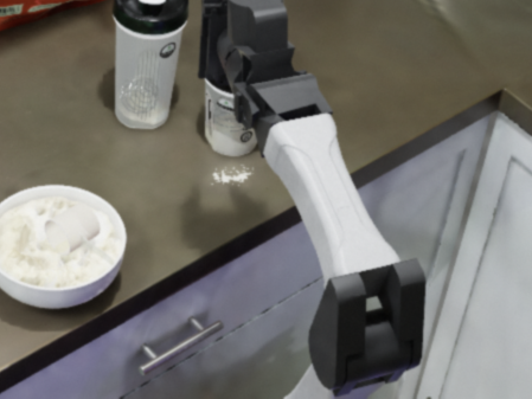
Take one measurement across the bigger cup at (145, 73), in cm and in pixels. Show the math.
Actual size ≈ 7.7 cm
Opposite edges: (115, 72), (175, 75)
Size in the image = √((175 - 115)² + (75 - 72)²) = 60 px
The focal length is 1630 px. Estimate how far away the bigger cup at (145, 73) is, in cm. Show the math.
Depth = focal length · actual size / size in the image = 1630 · 7.7 / 60 = 209.2 cm
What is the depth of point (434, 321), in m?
2.607
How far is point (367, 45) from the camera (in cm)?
231.0
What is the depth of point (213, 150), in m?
2.118
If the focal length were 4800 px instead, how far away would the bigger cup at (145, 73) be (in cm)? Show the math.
Depth = focal length · actual size / size in the image = 4800 · 7.7 / 60 = 616.0 cm
